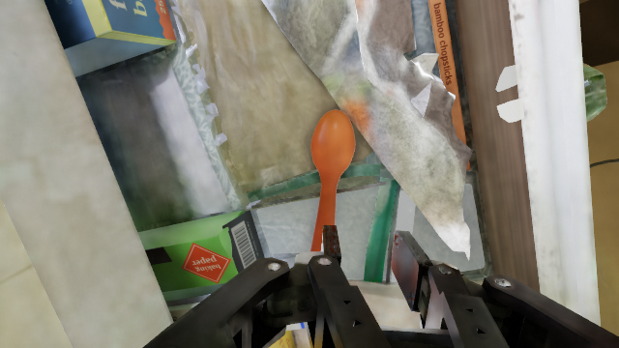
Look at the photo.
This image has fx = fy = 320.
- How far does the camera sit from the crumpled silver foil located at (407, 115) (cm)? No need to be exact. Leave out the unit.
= 21
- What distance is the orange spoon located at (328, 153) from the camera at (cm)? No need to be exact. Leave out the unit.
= 24
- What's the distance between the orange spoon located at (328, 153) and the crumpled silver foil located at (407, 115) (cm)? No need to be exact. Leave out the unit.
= 6
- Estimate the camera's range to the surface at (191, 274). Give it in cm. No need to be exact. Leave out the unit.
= 25
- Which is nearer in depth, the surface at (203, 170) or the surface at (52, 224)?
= surface at (52, 224)
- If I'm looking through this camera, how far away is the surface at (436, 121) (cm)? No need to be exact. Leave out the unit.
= 21
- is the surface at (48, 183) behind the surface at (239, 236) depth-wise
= No
